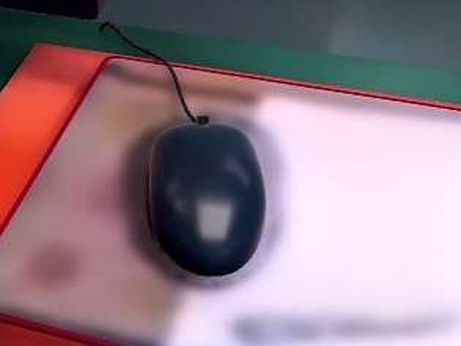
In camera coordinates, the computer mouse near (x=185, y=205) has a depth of 51.3 cm.
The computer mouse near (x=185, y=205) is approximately 6.0 cm in width.
